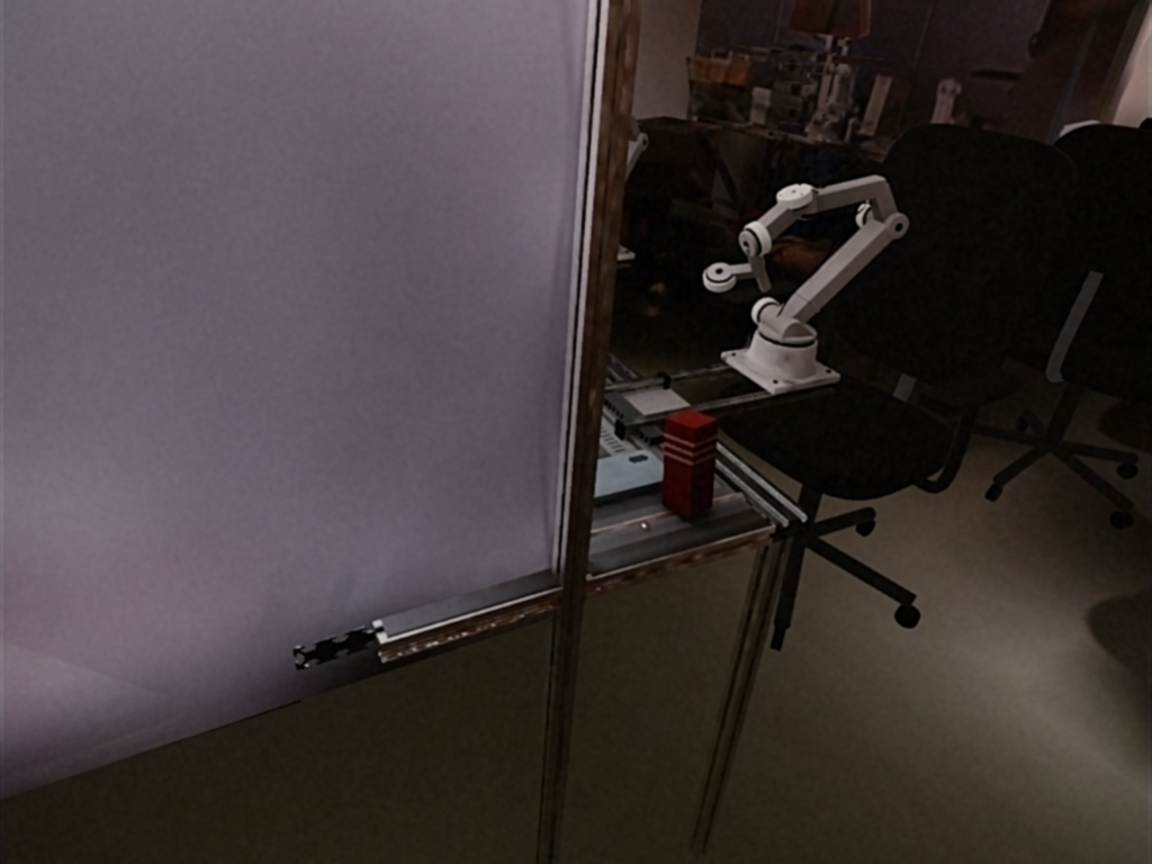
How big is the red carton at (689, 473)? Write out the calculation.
Actual size ~ 13.2 cm
Endpoints: (688, 517), (691, 410)
Size in the image = sqrt((691 - 688)**2 + (517 - 410)**2) = 107 px
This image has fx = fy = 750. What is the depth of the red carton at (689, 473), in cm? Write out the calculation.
Distance = focal length * actual size / size in the image = 750 * 13.2 / 107 = 92.5 cm
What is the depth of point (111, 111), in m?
0.462
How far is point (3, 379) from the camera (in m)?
0.504
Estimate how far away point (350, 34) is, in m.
0.502
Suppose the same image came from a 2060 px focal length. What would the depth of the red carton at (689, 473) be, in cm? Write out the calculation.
Distance = focal length * actual size / size in the image = 2060 * 13.2 / 107 = 254.1 cm
